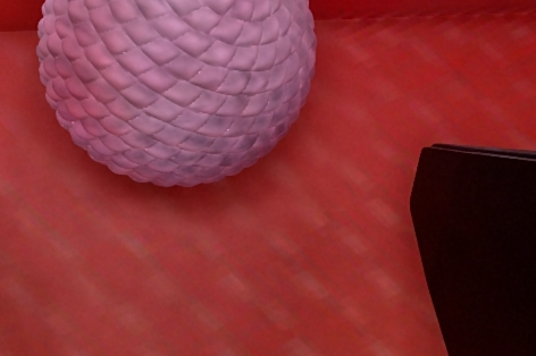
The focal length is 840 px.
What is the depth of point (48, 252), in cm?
13.3
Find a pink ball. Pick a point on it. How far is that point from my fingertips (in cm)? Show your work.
Where the fingertips would meet: pixel (166, 172), depth ≈ 11.4 cm
Pink ball: pixel (157, 74), depth ≈ 10.5 cm
Forward = object depth - fingertip depth = 10.5 - 11.4 = -0.9 cm
Right of the fingertips ≈ -0.1 cm
Down from the fingertips ≈ -1.3 cm
Total distance = √(forward² + right² + down²) = √((-0.9)² + (-0.1)² + (-1.3)²) = 1.6 cm
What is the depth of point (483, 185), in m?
0.09
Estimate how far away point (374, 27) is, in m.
0.15
